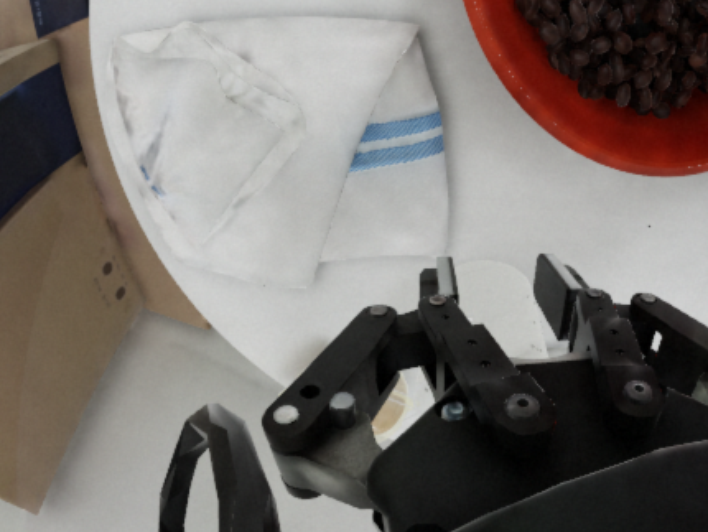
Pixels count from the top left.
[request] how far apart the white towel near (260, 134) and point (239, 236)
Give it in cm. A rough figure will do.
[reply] 9
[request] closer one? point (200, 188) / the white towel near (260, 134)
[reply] white towel near (260, 134)
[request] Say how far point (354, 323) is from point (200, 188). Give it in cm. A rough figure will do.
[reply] 18
